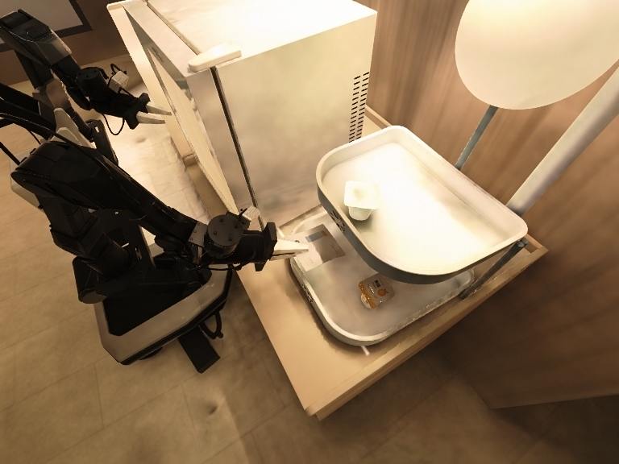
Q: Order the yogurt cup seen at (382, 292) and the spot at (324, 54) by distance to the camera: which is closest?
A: spot at (324, 54)
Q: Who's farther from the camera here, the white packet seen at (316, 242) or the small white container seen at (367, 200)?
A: white packet
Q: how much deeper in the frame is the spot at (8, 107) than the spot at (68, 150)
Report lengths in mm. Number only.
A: 249
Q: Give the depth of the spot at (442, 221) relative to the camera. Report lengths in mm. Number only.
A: 550
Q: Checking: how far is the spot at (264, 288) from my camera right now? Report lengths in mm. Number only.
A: 720
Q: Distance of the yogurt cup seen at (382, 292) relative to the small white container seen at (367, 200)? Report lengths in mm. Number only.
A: 226
